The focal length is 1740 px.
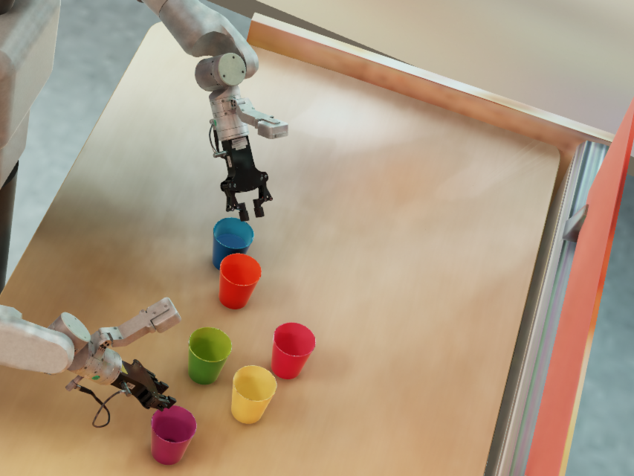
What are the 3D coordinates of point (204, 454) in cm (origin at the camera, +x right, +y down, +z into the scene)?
(-18.7, 36.0, 289.8)

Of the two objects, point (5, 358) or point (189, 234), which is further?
point (189, 234)

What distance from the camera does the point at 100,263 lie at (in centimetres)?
312.4

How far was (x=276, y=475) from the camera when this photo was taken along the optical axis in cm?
289.9

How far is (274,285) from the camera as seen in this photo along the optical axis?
3.17 m

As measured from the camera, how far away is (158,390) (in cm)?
282.1

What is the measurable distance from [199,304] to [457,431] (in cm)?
51.0

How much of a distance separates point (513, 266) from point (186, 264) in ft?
2.08

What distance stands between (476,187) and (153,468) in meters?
0.96

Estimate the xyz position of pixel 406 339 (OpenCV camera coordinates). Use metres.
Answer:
(0.162, 0.184, 3.153)

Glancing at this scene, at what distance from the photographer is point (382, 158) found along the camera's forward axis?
3451 mm

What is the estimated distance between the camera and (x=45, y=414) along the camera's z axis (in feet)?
9.46

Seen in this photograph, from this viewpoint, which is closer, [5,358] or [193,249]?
[5,358]

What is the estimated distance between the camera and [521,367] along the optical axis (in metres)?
3.19

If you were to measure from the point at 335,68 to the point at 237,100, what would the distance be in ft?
1.84

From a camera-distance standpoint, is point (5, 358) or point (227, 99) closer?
point (5, 358)

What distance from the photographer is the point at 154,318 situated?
266.9 centimetres

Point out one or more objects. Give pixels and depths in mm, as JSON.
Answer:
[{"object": "red plastic cup", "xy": [239, 275], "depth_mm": 3130}, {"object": "pinkish-red plastic cup", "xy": [285, 364], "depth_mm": 2995}, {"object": "green plastic cup", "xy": [215, 344], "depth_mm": 2996}, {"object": "purple plastic cup", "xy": [174, 443], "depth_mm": 2803}, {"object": "yellow plastic cup", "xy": [248, 390], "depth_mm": 2975}]
